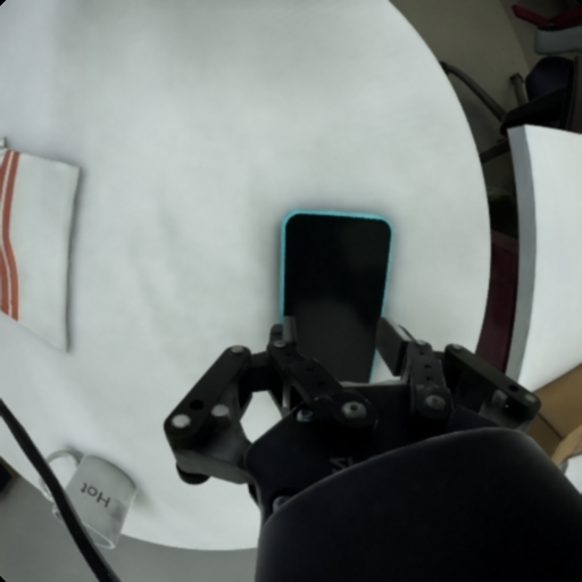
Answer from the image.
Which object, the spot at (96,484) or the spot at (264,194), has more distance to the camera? the spot at (96,484)
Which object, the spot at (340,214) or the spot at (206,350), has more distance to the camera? the spot at (206,350)
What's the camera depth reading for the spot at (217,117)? 6.0 inches
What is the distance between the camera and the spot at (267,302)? 7.4 inches
